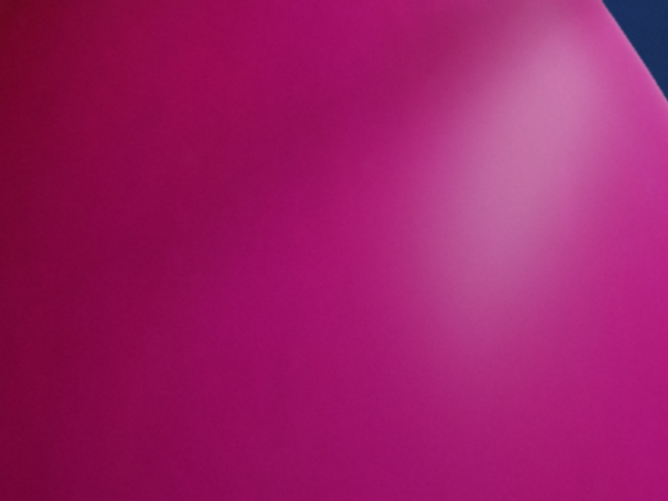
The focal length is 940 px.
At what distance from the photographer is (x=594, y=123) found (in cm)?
4.5

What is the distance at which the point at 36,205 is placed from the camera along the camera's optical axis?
4.0cm

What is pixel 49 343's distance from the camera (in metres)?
0.038

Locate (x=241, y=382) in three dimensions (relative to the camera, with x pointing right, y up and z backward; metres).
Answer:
(-0.004, -0.005, -0.036)

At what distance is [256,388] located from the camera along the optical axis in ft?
0.119

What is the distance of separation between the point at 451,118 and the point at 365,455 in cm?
1.5

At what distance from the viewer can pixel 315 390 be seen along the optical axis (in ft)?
0.119

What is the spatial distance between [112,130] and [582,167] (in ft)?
0.069

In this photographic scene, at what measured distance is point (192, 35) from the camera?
41 mm

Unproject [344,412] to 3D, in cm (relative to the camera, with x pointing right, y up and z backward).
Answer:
(0.0, -0.6, -3.6)

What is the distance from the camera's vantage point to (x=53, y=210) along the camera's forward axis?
40mm

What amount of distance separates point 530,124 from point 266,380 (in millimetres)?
17

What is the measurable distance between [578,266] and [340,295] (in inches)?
0.43

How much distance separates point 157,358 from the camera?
0.037 m

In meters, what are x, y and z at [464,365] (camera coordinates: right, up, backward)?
(0.005, -0.005, -0.038)

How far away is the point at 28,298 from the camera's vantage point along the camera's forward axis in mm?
39
